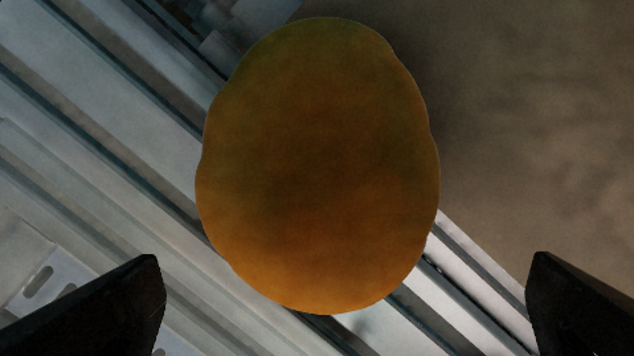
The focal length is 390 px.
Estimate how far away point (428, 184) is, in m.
0.10
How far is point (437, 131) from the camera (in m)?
0.14
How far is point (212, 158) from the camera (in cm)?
10.0
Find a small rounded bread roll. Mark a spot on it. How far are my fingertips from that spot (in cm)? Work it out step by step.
Where the fingertips would meet: at (348, 274), depth ≈ 9.2 cm
Small rounded bread roll: at (270, 181), depth ≈ 9.9 cm
Ahead = object depth - fingertip depth = 9.9 - 9.2 = 0.7 cm
Right of the fingertips ≈ -2.0 cm
Down from the fingertips ≈ -2.1 cm
Distance = √(ahead² + right² + down²) = √(0.7² + (-2.0)² + (-2.1)²) = 3.0 cm
